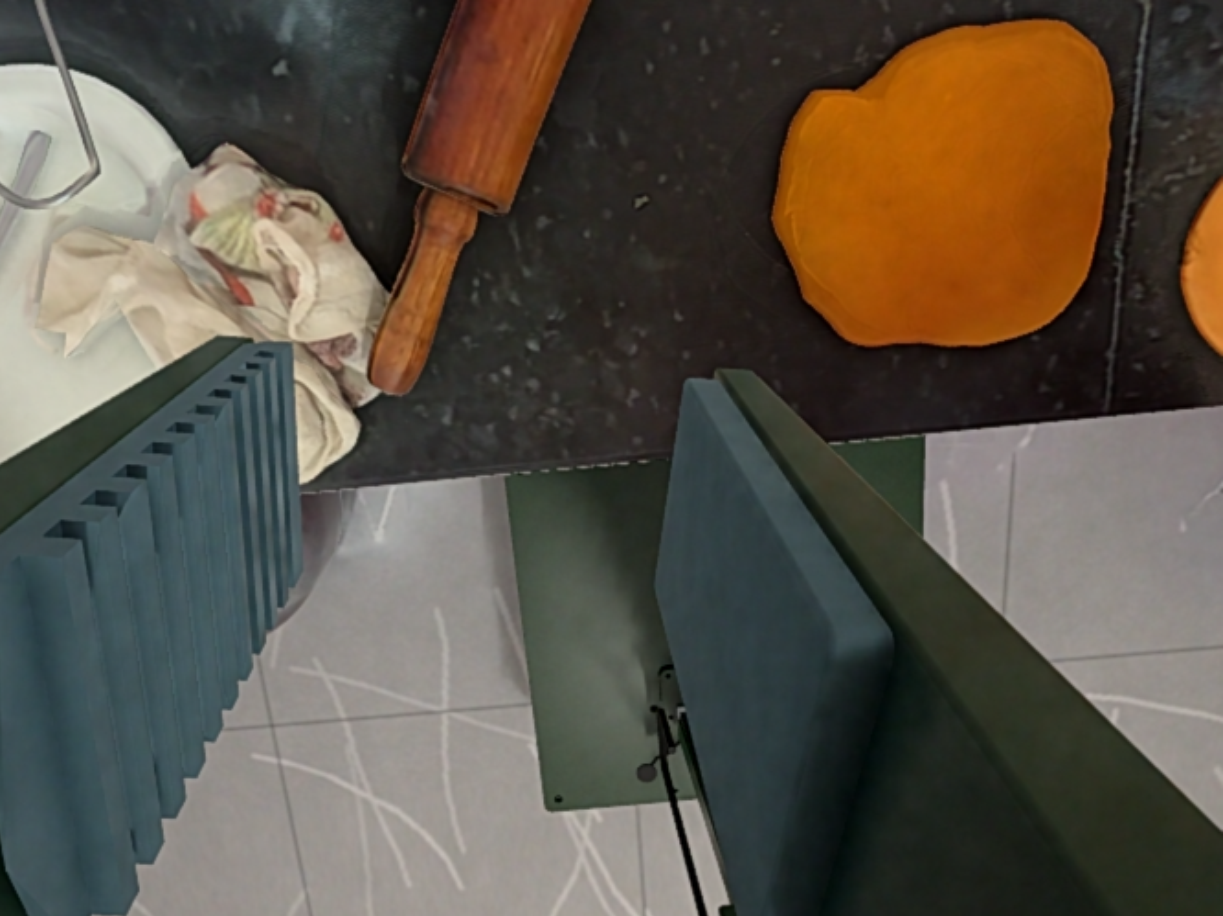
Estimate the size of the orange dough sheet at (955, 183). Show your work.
Actual span ~ 15.5 cm
Edges: (778, 183), (1105, 183)
Apparent span = 1105 - 778 = 327 px
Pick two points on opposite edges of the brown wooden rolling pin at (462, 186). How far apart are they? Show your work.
Actual span ~ 5.1 cm
Edges: (402, 163), (510, 205)
Apparent span = sqrt((510 - 402)**2 + (205 - 163)**2) = 116 px
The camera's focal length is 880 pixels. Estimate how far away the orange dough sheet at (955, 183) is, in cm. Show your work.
Depth = focal length * actual span / apparent span = 880 * 15.5 / 327 = 41.7 cm
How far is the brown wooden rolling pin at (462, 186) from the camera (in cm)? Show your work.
Depth = focal length * actual span / apparent span = 880 * 5.1 / 116 = 38.7 cm
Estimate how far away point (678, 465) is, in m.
0.082
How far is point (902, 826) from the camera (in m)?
0.039
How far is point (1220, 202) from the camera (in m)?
0.423
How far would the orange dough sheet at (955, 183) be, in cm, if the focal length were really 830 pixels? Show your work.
Depth = focal length * actual span / apparent span = 830 * 15.5 / 327 = 39.3 cm
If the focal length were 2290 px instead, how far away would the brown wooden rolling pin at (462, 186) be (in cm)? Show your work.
Depth = focal length * actual span / apparent span = 2290 * 5.1 / 116 = 100.7 cm
